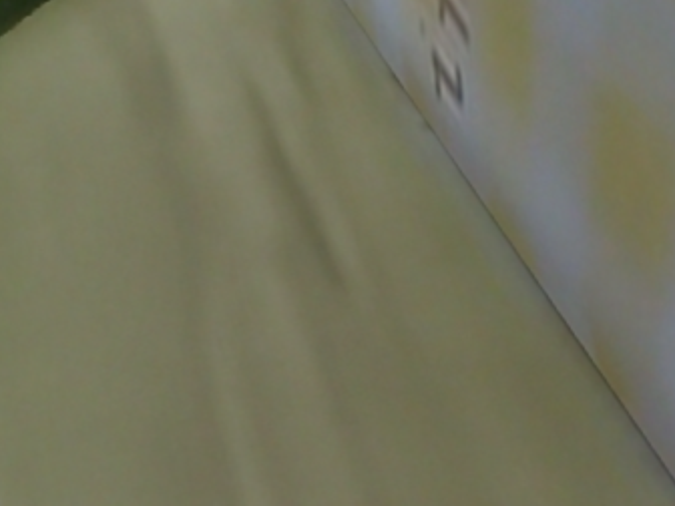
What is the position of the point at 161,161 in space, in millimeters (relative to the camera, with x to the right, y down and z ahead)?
(-34, -17, 273)

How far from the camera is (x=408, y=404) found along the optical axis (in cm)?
21.7

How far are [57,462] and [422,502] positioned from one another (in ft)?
0.177

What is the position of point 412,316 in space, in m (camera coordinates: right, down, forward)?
(0.012, 0.010, 0.235)

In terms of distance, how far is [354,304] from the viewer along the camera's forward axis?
23.7 cm

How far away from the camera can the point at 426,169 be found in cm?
27.1

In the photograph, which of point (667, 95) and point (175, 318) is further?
point (175, 318)

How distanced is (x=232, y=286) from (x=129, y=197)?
3.4 cm

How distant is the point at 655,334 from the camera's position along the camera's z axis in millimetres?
213

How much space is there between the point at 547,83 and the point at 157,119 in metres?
0.088

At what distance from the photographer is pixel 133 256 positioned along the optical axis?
0.248 metres

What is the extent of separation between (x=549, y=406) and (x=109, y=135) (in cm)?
11.0

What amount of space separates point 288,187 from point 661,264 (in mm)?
82

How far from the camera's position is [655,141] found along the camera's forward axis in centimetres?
20.2

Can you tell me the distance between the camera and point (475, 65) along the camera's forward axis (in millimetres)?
265

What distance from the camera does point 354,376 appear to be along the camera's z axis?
222 millimetres

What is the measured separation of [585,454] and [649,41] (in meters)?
0.059

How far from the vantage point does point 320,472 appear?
0.205 metres

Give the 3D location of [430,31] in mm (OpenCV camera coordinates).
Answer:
(18, -44, 285)
